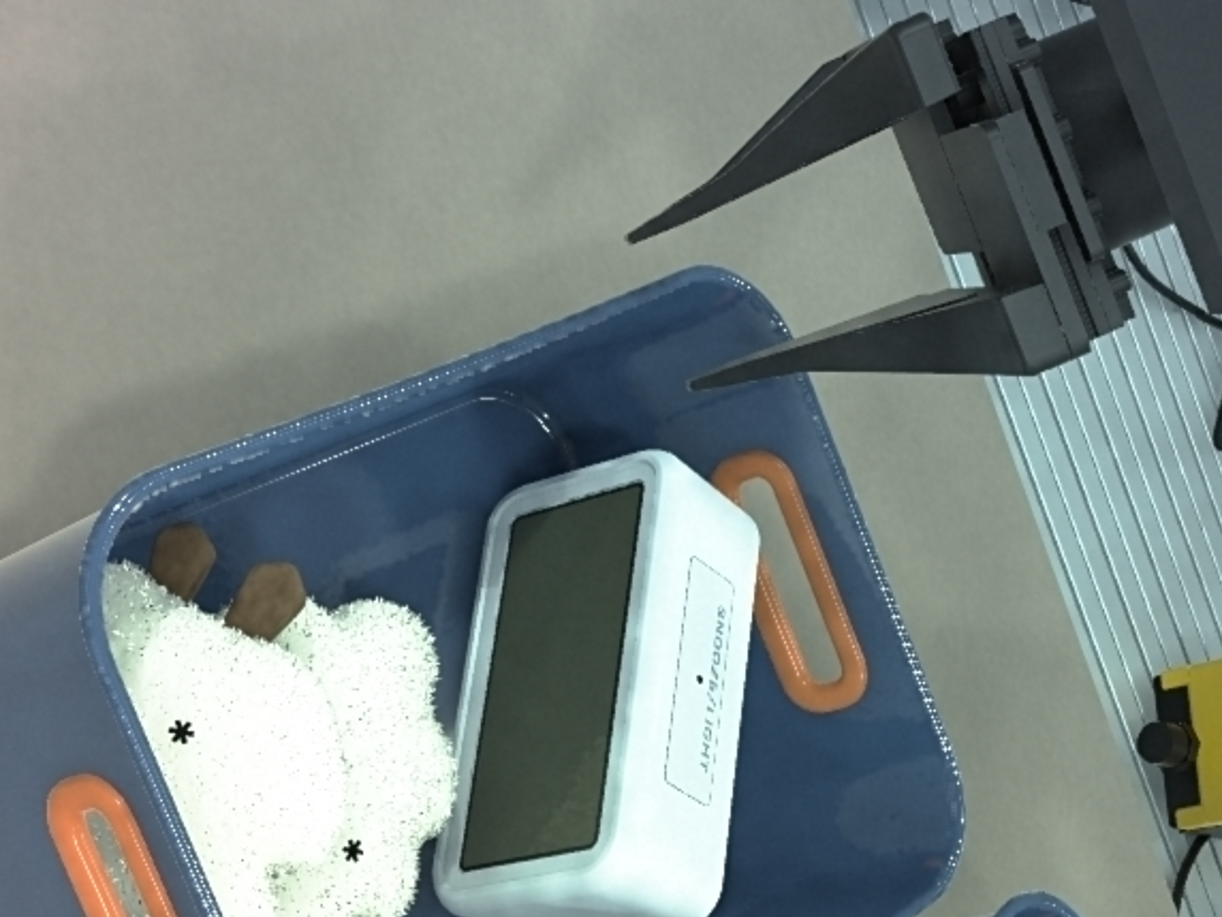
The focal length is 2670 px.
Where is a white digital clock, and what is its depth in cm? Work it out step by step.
Pixel: (605, 682)
Edges: (463, 679), (741, 719)
Apparent size = sqrt((741 - 463)^2 + (719 - 679)^2) = 281 px
Actual size ≈ 8.3 cm
Depth = focal length * actual size / apparent size = 2670 * 8.3 / 281 = 78.9 cm
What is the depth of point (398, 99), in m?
0.824
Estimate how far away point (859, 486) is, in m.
0.967
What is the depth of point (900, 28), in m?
0.629
